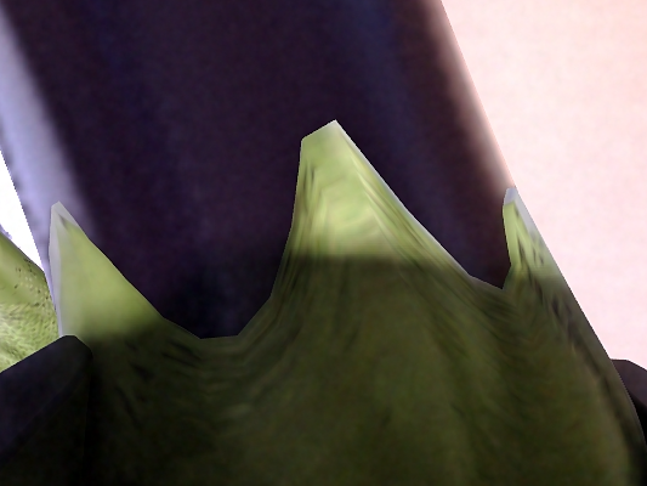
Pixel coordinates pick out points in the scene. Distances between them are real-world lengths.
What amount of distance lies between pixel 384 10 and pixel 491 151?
0.022 meters

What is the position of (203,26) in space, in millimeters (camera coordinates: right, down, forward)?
(-14, -24, 115)

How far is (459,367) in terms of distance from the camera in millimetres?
83

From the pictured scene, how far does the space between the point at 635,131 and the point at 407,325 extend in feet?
0.493

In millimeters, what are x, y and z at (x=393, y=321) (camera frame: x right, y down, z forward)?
(6, 6, 85)

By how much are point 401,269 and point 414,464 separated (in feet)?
0.061

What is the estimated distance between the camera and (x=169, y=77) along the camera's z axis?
11.2 cm

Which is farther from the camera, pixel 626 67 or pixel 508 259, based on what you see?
pixel 626 67

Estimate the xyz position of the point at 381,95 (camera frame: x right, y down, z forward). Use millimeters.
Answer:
(6, -16, 110)

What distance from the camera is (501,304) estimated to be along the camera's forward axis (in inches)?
3.59

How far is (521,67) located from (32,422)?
16.9 cm

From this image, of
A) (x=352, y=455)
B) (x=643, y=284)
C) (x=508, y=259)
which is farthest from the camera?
(x=643, y=284)

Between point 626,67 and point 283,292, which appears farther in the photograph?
point 626,67

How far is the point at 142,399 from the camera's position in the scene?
9.0 cm

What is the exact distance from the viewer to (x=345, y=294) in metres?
0.087

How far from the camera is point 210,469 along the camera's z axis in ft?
0.268

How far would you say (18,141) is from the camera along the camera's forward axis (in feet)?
0.431

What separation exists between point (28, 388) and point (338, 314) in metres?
0.028

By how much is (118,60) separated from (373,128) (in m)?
0.032

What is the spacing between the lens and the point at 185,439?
8.5 centimetres

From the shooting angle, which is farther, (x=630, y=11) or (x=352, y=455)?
(x=630, y=11)

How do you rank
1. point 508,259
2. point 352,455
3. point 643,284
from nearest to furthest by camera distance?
point 352,455, point 508,259, point 643,284

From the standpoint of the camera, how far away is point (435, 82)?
0.118 metres
